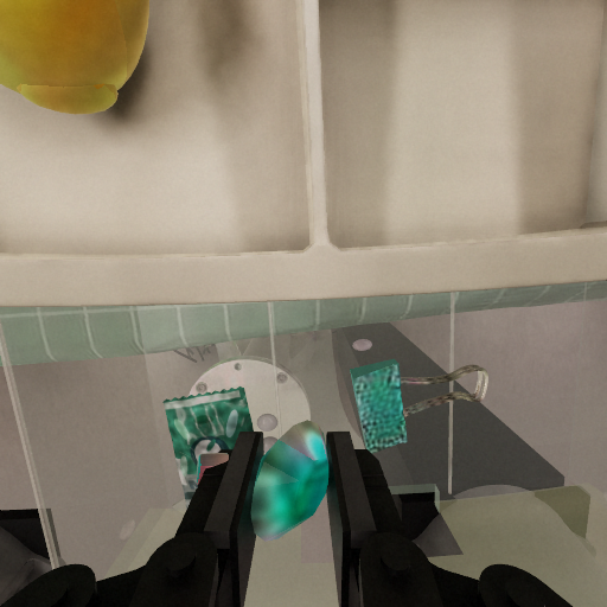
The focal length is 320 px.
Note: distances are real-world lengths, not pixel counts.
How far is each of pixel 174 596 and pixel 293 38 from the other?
9.9cm

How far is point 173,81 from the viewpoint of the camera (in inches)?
2.48

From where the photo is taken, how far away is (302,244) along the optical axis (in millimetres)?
68

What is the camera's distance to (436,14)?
0.061 metres

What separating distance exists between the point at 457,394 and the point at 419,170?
10.5cm

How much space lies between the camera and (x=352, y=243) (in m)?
0.068

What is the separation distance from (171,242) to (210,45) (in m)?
0.039

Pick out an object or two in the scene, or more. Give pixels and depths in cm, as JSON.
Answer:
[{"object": "teal gem", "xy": [293, 474], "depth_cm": 8.1}, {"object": "teal binder clip", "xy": [387, 423], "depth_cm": 13.3}]

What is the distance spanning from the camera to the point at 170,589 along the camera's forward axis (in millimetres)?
51

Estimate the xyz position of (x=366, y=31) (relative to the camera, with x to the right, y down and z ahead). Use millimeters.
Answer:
(12, -52, 61)

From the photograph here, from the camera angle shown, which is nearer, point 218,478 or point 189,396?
point 218,478

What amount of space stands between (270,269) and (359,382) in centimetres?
9.6

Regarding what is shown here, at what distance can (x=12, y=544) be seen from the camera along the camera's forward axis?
0.957ft

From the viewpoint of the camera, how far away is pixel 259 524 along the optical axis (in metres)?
0.079

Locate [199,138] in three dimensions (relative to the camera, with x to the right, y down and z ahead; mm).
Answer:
(-21, -34, 65)

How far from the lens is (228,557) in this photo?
0.062 metres

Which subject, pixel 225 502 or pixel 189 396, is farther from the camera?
pixel 189 396
